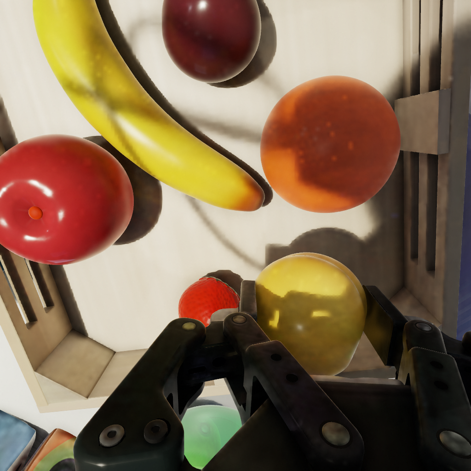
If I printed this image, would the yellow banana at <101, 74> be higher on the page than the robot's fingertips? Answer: yes
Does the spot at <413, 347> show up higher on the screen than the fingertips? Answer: no
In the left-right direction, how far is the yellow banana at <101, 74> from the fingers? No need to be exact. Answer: left: 11 cm
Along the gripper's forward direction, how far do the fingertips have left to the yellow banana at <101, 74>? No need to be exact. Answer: 3 cm
